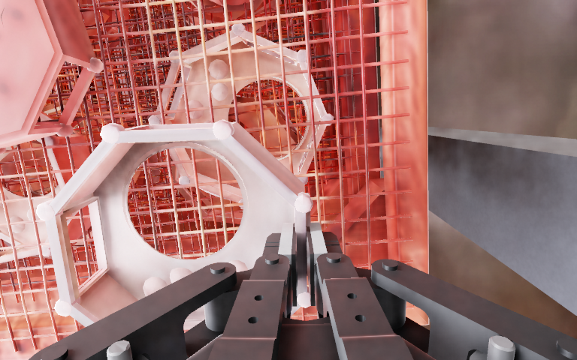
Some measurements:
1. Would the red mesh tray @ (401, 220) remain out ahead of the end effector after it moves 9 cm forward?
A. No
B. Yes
A.
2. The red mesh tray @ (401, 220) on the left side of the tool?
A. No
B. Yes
A.
